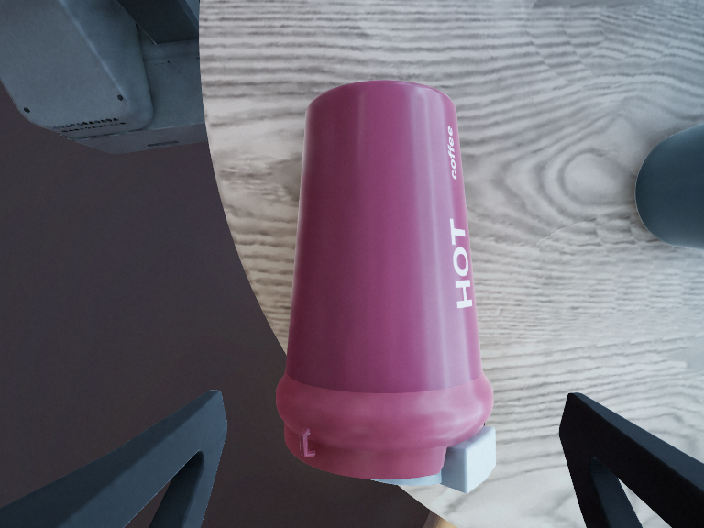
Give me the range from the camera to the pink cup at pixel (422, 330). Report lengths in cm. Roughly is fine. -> The camera is 14 centimetres from the pink cup at pixel (422, 330).
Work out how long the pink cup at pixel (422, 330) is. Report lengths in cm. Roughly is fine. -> It comes to about 11 centimetres.
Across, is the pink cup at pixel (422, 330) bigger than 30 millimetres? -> yes
